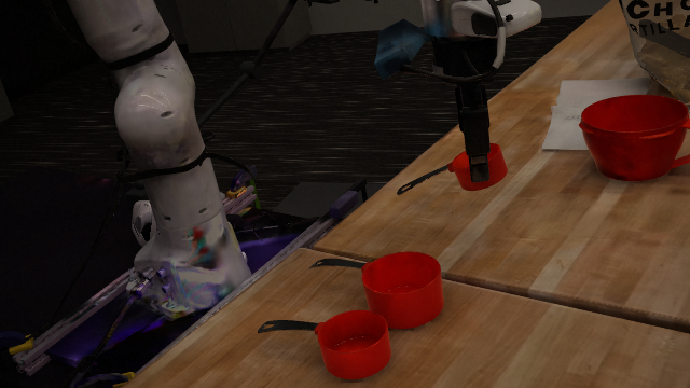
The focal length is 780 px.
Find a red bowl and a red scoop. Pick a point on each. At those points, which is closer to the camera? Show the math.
Red bowl: at (650, 146), depth: about 101.0 cm
Red scoop: at (357, 332), depth: about 83.9 cm
Comparison: 83.9 < 101.0
Closer to the camera: red scoop
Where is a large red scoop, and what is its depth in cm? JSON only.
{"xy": [394, 298], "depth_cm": 82.5}
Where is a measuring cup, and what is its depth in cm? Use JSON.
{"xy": [496, 167], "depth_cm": 92.5}
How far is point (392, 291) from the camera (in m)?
0.91
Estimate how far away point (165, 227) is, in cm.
121.9
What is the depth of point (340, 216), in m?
1.42
